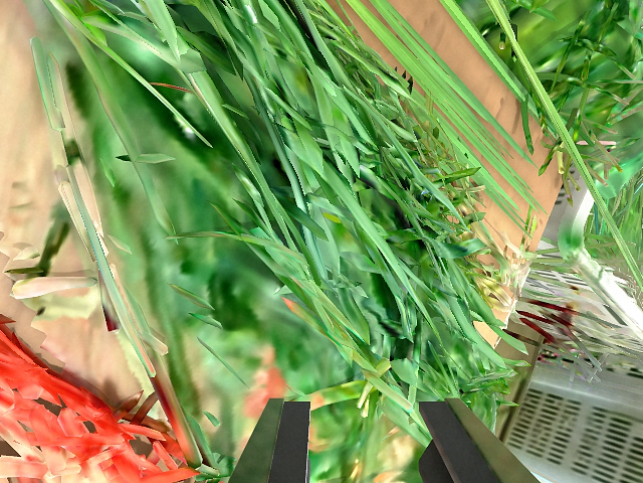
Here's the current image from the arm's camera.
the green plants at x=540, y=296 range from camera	0.973 metres.
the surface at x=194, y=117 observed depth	0.255 metres.
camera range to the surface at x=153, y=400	0.325 metres.
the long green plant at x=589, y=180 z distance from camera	0.288 metres.
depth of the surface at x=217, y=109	0.245 metres.
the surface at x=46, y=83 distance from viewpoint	0.243 metres.
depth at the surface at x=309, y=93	0.283 metres.
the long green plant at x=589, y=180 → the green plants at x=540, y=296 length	0.734 metres.
